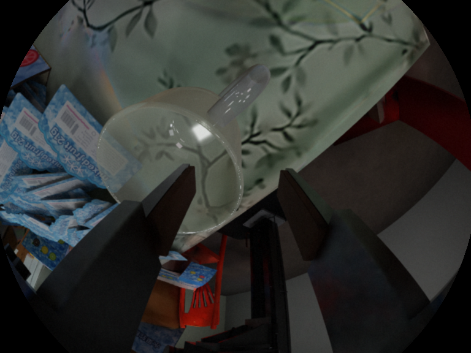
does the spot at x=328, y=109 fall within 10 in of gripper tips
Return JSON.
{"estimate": true}
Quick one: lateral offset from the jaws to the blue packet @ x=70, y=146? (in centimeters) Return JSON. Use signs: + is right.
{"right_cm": -19.3}
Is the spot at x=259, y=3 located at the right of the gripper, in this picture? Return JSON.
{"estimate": true}
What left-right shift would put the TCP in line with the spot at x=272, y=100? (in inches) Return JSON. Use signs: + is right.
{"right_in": 1.3}
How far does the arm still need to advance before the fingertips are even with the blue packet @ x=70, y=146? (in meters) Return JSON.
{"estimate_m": 0.047}
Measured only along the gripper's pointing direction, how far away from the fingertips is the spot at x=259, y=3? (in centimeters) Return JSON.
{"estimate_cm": 5.4}
